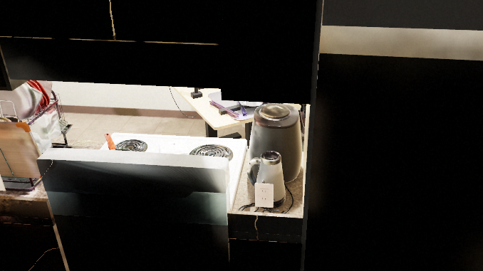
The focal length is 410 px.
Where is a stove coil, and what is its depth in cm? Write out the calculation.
Pixel: (211, 149)
Edges: (198, 150), (226, 152)
Size in the image = √((226 - 198)² + (152 - 150)²) = 28 px
Physical size ≈ 15.0 cm
Distance = focal length × physical size / size in the image = 410 × 15.0 / 28 = 219.6 cm
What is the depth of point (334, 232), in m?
1.72
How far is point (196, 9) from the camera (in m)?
1.30
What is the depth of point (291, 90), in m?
1.41
